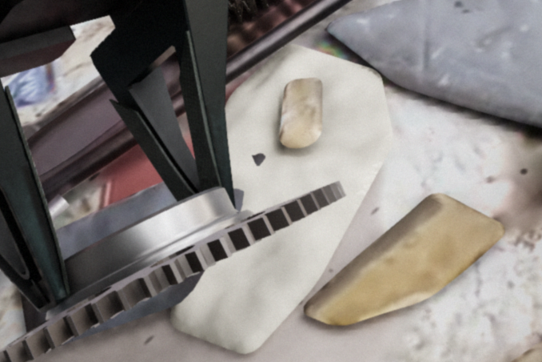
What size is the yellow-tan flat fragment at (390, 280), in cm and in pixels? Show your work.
True size: about 6.3 cm
Edges: (338, 325), (474, 209)
Size in the image = sqrt((474 - 338)^2 + (325 - 209)^2) = 179 px
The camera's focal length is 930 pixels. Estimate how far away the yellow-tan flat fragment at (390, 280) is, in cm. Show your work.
Depth = focal length * true size / size in the image = 930 * 6.3 / 179 = 32.7 cm
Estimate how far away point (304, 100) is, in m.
0.394
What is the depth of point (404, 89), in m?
0.398
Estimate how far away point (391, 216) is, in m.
0.351
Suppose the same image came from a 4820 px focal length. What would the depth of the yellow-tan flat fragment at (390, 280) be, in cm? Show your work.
Depth = focal length * true size / size in the image = 4820 * 6.3 / 179 = 169.6 cm
